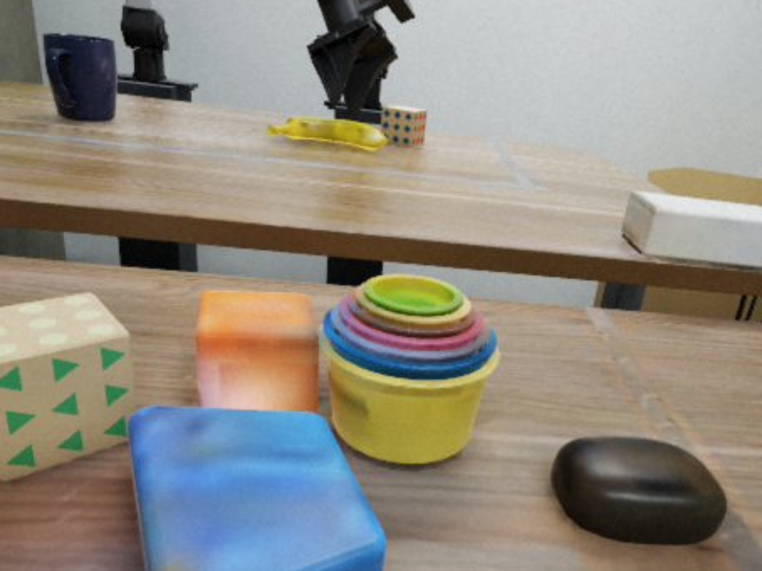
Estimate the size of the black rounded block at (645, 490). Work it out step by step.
Real size ≈ 7.8 cm
Edge pixels: (552, 483), (726, 497)
Size in pixels = sqrt((726 - 552)^2 + (497 - 483)^2) = 175 px
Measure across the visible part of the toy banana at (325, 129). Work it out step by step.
Real size ≈ 15.5 cm
Edge pixels: (282, 124), (386, 138)
Size in pixels = sqrt((386 - 282)^2 + (138 - 124)^2) = 105 px
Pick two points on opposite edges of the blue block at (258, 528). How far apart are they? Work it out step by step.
Real size ≈ 7.9 cm
Edge pixels: (141, 545), (374, 513)
Size in pixels = sqrt((374 - 141)^2 + (545 - 513)^2) = 235 px
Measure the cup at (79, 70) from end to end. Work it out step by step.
Real size ≈ 10.9 cm
Edge pixels: (79, 35), (79, 120)
Size in pixels = 120 - 35 = 85 px
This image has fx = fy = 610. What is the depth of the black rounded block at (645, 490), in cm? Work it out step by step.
Distance = focal length * real size / size in pixels = 610 * 7.8 / 175 = 27.2 cm
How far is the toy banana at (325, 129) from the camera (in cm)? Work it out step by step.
Distance = focal length * real size / size in pixels = 610 * 15.5 / 105 = 90.0 cm
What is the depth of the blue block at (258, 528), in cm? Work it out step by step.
Distance = focal length * real size / size in pixels = 610 * 7.9 / 235 = 20.5 cm
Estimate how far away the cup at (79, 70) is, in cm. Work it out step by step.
Distance = focal length * real size / size in pixels = 610 * 10.9 / 85 = 78.2 cm
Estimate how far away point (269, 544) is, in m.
0.210
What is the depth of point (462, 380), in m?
0.280
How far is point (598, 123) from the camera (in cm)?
203.3
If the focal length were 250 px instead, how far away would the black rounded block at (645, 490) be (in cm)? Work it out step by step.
Distance = focal length * real size / size in pixels = 250 * 7.8 / 175 = 11.1 cm
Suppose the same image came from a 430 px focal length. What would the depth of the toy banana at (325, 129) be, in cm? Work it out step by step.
Distance = focal length * real size / size in pixels = 430 * 15.5 / 105 = 63.5 cm
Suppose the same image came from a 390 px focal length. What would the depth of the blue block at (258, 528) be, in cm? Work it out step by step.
Distance = focal length * real size / size in pixels = 390 * 7.9 / 235 = 13.1 cm
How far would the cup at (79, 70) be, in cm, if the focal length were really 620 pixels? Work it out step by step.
Distance = focal length * real size / size in pixels = 620 * 10.9 / 85 = 79.5 cm
